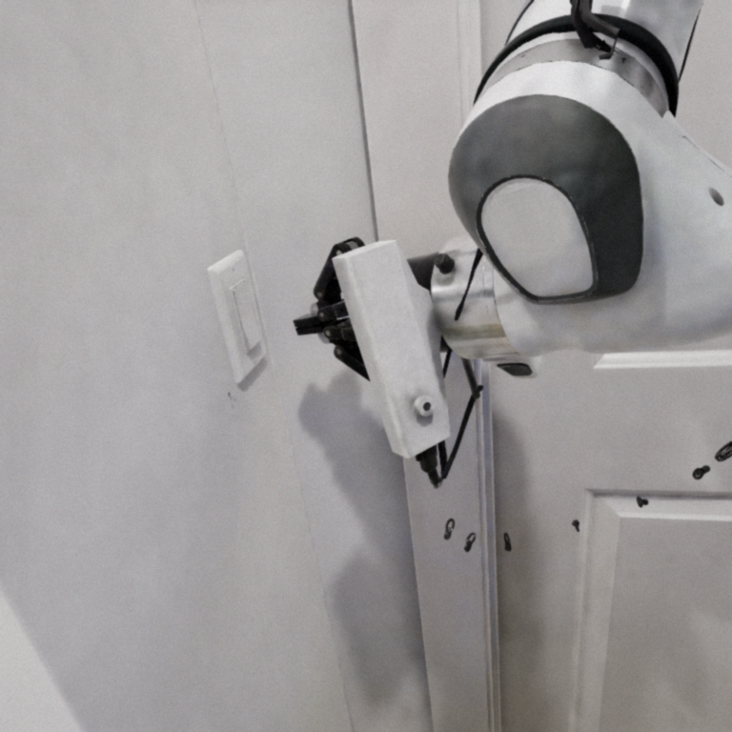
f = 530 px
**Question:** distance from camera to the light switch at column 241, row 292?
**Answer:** About 50.5 cm.

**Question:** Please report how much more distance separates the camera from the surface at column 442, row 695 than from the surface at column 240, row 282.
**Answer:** About 26.9 cm.

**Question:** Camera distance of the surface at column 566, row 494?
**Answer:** About 71.0 cm.

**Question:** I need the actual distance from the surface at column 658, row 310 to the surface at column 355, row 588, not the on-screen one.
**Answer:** About 59.6 cm.

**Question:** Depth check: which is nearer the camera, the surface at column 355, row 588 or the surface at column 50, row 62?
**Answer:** The surface at column 50, row 62.

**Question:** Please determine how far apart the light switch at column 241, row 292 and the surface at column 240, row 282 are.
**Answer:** About 0.9 cm.

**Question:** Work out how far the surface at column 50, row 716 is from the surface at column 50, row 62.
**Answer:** About 37.4 cm.

